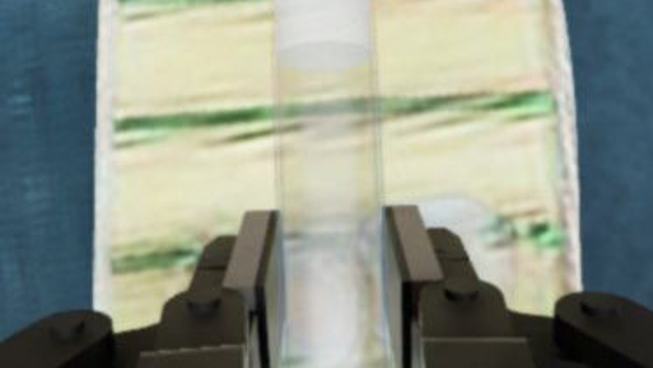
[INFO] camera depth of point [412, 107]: 181 mm
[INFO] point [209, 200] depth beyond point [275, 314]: 39 mm
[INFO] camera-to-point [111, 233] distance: 179 mm
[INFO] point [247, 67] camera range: 184 mm
